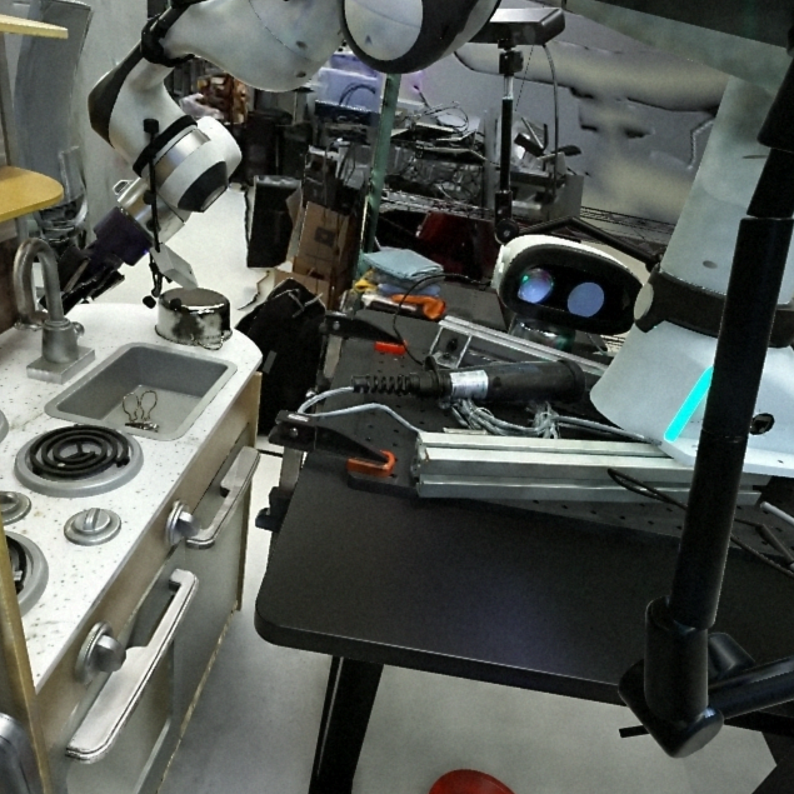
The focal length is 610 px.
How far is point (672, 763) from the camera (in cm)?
113.8
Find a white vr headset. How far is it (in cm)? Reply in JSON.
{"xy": [602, 300], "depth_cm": 79.3}
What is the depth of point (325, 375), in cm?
77.3
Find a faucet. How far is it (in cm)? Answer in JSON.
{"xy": [56, 346], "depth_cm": 84.4}
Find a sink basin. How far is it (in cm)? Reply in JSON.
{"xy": [143, 361], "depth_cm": 98.9}
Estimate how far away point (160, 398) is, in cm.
98.4
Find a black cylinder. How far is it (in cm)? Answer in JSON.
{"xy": [568, 380], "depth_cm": 64.2}
